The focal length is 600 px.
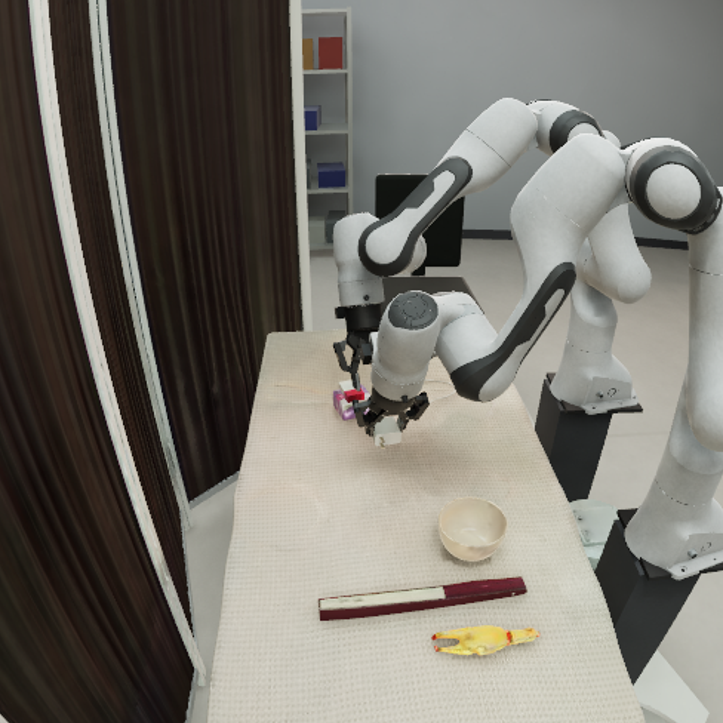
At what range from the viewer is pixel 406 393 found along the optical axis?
0.937 meters

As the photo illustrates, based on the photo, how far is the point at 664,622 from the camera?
0.984 metres

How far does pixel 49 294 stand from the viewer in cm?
79.2

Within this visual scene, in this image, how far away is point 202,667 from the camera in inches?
57.27

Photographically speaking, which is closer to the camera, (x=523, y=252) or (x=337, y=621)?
(x=523, y=252)

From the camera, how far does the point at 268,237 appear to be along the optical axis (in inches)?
74.30

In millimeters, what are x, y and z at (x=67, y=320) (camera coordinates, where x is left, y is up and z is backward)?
(455, 71, -851)

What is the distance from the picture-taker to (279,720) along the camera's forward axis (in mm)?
690

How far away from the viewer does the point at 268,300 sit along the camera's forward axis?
78.00 inches

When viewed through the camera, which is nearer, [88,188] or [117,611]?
[117,611]

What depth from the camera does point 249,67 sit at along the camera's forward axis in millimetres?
1589

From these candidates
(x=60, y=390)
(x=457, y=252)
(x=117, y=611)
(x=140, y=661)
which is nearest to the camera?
(x=60, y=390)

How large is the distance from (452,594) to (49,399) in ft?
2.209

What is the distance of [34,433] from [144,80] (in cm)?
103.6

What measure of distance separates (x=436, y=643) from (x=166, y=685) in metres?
0.732

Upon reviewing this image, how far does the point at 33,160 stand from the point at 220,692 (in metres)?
0.792

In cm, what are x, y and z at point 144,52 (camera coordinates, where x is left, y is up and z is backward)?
(54.6, 79.9, -132.3)
